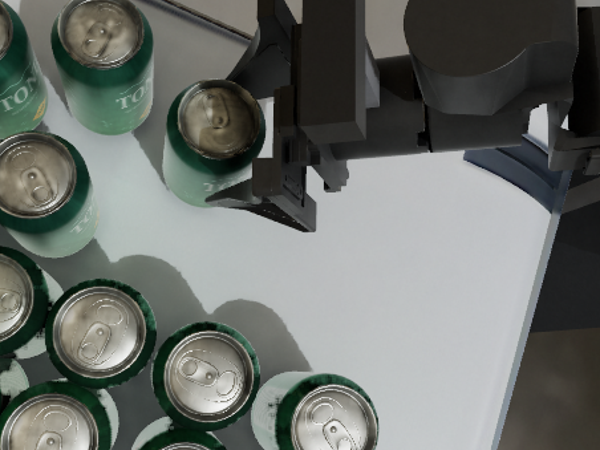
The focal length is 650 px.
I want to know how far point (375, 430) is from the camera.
0.397 m

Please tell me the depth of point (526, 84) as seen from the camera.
0.317 m

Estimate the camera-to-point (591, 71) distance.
0.342 m

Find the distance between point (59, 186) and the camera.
0.389 m

